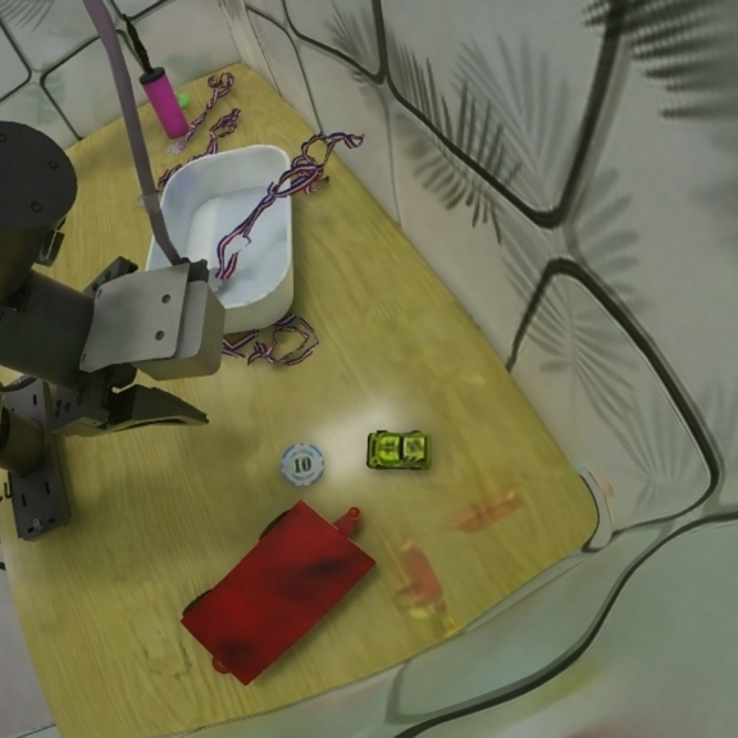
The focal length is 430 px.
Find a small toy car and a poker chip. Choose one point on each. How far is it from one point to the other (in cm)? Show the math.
Small toy car: pixel (378, 458), depth ≈ 36.8 cm
Poker chip: pixel (305, 460), depth ≈ 38.3 cm
Difference across the image ≈ 6.5 cm
Depth difference = 38.3 − 36.8 = 1.5 cm
Total distance = √(difference across the image² + depth difference²) = √(6.5² + 1.5²) = 6.7 cm
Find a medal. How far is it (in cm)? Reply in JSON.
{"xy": [270, 190], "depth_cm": 43.8}
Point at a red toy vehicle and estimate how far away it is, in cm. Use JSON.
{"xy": [269, 591], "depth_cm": 30.9}
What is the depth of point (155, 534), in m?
0.374
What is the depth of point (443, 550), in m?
0.338
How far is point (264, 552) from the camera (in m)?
0.322
